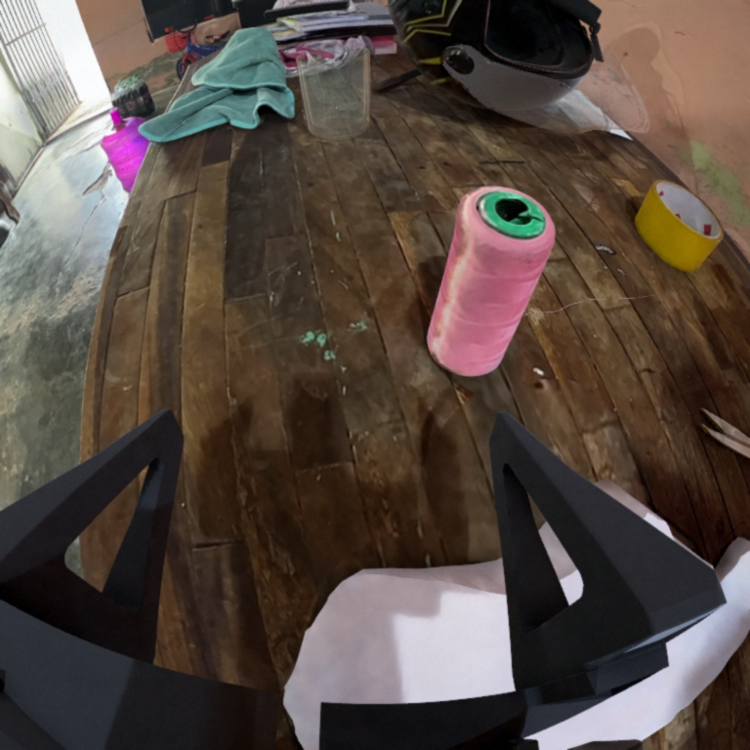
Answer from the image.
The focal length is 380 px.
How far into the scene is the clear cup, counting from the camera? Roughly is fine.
33 cm.
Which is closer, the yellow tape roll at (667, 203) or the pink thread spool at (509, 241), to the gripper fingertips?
The pink thread spool.
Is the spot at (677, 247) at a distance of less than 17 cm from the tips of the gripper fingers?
Nope.
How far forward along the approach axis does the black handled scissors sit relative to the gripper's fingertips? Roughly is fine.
4 cm.
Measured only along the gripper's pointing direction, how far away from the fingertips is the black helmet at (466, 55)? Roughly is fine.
34 cm.
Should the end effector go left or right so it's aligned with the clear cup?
Left.
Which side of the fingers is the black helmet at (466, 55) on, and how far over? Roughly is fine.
Right 10 cm.
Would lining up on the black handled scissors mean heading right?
Yep.
